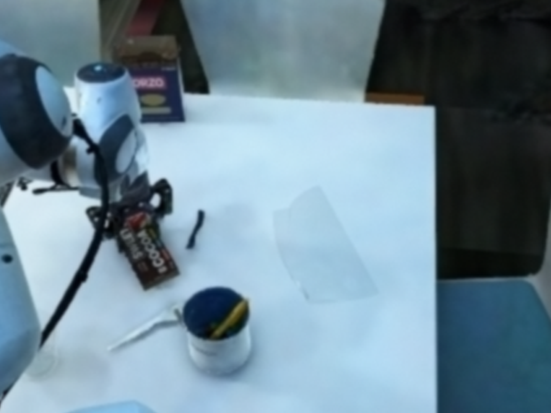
The thin translucent sheet located at [338, 278] is at a depth of 4.4 ft.
The 3D distance between the spot at [459, 366] and the white cup located at [221, 303] comes to 1.7 ft.
The camera is separated from the white cup located at [221, 303] by 4.1 ft.
Of the spot at [361, 69] and the spot at [459, 366], the shallower in depth is the spot at [459, 366].
The distance from the camera to the spot at [194, 51] is 9.8 ft.
